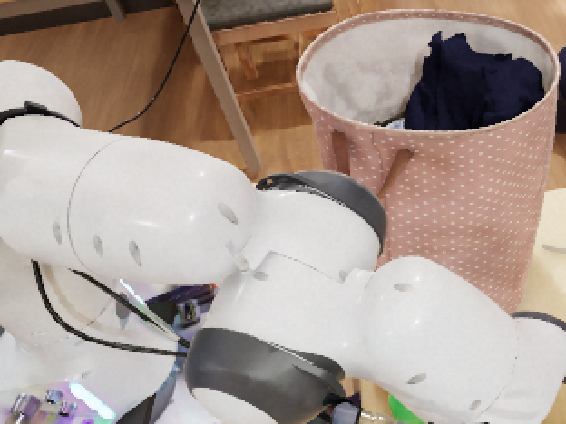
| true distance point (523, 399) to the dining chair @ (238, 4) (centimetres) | 183.1 |
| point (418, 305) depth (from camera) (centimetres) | 45.0 |
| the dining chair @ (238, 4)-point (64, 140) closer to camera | point (64, 140) |
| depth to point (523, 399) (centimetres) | 47.6 |
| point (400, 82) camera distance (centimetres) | 112.6 |
